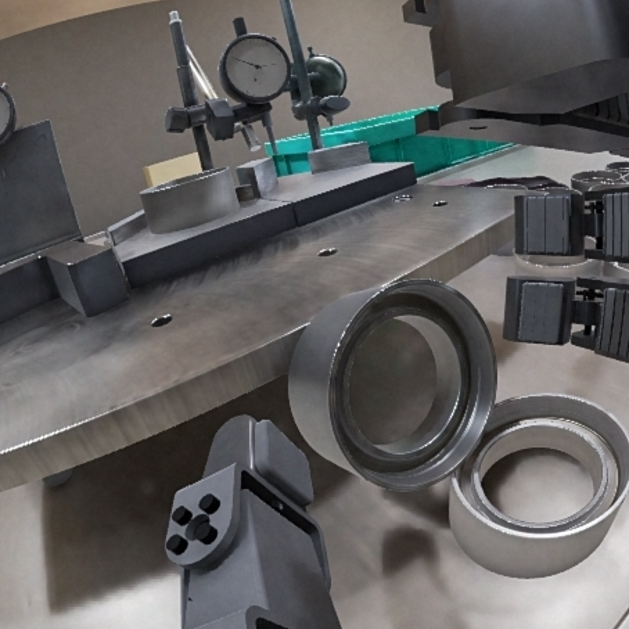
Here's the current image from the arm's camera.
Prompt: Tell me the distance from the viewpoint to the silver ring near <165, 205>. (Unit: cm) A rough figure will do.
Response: Estimated at 25 centimeters.

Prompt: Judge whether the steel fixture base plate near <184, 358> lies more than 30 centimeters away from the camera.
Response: no

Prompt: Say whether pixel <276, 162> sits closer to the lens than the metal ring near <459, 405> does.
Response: no

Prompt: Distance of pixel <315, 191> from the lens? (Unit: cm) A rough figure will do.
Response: It's roughly 28 centimeters from the lens.

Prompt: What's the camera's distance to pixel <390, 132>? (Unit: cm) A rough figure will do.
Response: The camera is 67 centimeters from pixel <390, 132>.

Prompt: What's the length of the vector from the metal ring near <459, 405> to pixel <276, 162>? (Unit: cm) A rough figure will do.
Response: It's about 93 centimeters.

